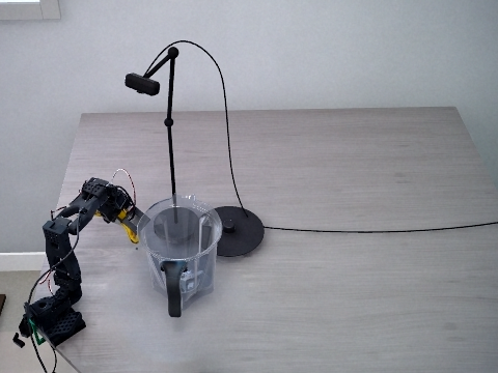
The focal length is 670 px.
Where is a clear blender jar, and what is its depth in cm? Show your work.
Pixel: (175, 226)
Edges: (170, 198), (200, 298)
Apparent size = √((200 − 170)² + (298 − 198)²) = 104 px
True size ≈ 24.0 cm
Depth = focal length × true size ÷ apparent size = 670 × 24.0 ÷ 104 = 154.6 cm
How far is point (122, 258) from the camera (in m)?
1.639
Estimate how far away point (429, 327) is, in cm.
147.3
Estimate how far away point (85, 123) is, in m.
2.061
